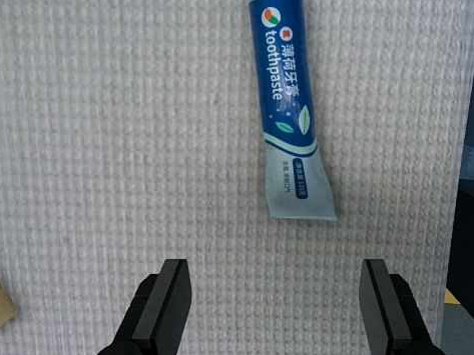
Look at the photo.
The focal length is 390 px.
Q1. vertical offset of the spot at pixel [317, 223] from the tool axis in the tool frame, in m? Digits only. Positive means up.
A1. -0.074

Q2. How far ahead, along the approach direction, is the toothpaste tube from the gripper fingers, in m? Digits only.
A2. 0.144

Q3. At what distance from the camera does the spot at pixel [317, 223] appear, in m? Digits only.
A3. 0.307

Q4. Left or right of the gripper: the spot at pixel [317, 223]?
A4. right

